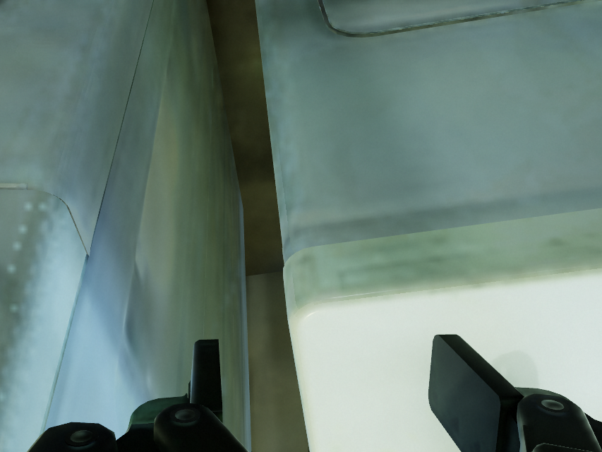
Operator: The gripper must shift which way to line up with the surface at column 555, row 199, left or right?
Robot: right
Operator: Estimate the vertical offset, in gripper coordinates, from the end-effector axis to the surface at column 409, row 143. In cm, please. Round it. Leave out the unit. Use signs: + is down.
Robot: -5
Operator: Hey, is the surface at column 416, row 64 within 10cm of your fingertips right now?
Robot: No
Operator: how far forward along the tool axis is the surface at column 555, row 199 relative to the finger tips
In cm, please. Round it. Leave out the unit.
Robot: 6
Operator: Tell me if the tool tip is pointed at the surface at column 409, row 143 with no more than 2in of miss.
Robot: No
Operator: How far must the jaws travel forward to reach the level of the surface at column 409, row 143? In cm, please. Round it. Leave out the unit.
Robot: 11
